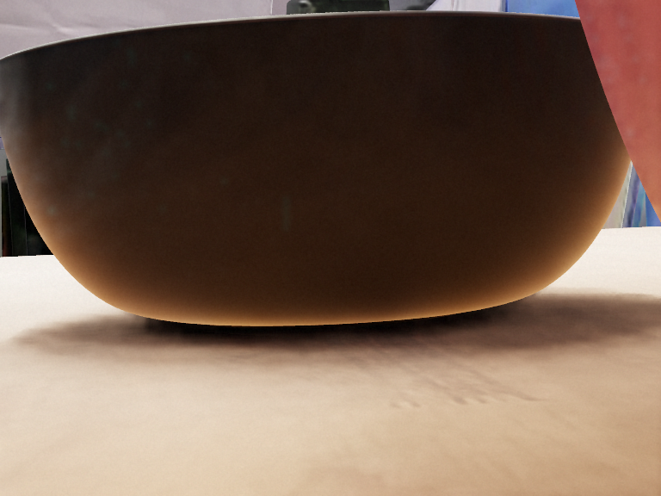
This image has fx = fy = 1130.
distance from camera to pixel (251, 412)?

About 16.5 cm

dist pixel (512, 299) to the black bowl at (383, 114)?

About 7.0 cm

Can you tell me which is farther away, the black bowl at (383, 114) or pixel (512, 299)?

Pixel (512, 299)

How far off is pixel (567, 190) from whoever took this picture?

About 24.8 cm

